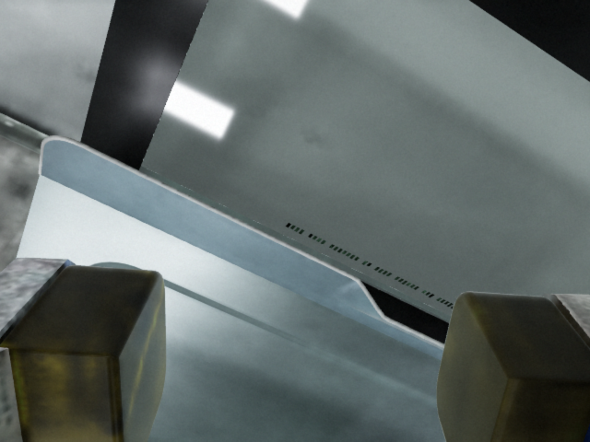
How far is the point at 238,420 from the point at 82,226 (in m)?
0.118

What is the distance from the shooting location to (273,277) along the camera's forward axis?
16.9 cm

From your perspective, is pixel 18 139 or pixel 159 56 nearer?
pixel 159 56

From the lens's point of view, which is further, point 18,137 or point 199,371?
point 18,137

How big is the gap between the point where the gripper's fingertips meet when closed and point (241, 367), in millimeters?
155

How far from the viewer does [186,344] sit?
0.205m

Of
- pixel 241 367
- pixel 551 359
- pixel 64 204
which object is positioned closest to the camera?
pixel 551 359

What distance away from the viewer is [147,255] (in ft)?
0.561

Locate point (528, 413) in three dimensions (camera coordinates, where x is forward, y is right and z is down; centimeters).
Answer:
(4.6, 2.0, 1.6)

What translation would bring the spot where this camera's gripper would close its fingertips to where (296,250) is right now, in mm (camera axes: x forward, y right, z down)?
(88, -1, -4)

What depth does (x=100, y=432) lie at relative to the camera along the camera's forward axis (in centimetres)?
4.7

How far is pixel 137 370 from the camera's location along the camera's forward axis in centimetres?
5.1

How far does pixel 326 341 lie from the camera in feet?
0.617

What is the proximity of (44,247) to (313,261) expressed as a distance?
8.7cm

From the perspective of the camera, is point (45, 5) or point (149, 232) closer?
point (149, 232)

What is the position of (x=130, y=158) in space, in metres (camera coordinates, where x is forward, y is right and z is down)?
(0.221, -0.065, -0.025)

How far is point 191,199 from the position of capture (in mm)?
144

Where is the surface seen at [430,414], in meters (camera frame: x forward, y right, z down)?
(0.215, 0.053, 0.077)

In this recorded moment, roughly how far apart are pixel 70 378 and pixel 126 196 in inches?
4.44

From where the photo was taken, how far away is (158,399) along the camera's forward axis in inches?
2.38

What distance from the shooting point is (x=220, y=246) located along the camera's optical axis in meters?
0.161

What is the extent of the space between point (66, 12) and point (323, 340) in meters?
0.160

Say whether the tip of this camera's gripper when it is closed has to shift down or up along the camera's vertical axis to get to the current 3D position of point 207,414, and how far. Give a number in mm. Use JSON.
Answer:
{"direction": "down", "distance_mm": 72}

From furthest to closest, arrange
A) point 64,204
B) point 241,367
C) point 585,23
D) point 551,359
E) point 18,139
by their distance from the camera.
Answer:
point 18,139, point 241,367, point 64,204, point 585,23, point 551,359

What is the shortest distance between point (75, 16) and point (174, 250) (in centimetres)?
11.3

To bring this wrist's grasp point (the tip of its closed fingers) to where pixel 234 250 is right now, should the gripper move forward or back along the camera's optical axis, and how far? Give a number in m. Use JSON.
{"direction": "forward", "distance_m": 0.098}

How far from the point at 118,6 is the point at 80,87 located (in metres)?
0.083
